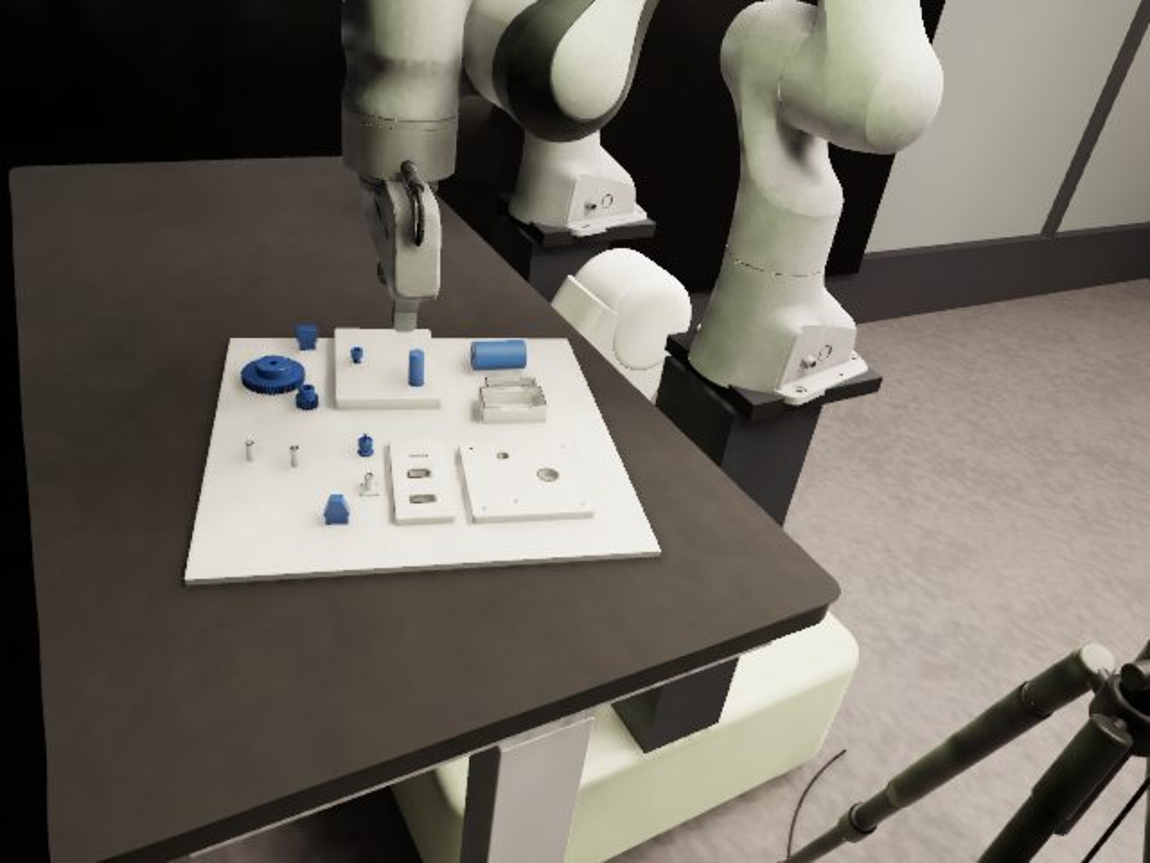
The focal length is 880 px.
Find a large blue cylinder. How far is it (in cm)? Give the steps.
Location: (486, 351)
Edge pixels: (470, 355), (526, 355)
Size in pixels = 526 − 470 = 56 px
True size ≈ 6.1 cm
Distance from the camera = focal length × true size / size in pixels = 880 × 6.1 / 56 = 95.9 cm
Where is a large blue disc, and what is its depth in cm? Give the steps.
Location: (274, 365)
Edge pixels: (240, 374), (305, 374)
Size in pixels = 305 − 240 = 65 px
True size ≈ 6.3 cm
Distance from the camera = focal length × true size / size in pixels = 880 × 6.3 / 65 = 85.3 cm
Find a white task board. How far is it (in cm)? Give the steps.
Location: (527, 453)
Edge pixels: (206, 460), (610, 436)
Size in pixels = √((610 − 206)² + (460 − 436)²) = 405 px
True size ≈ 38.5 cm
Distance from the camera = focal length × true size / size in pixels = 880 × 38.5 / 405 = 83.7 cm
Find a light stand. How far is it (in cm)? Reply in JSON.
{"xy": [1079, 774], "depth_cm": 56.5}
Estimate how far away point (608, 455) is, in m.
0.878
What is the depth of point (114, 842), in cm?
50.6
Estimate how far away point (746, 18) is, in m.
0.901
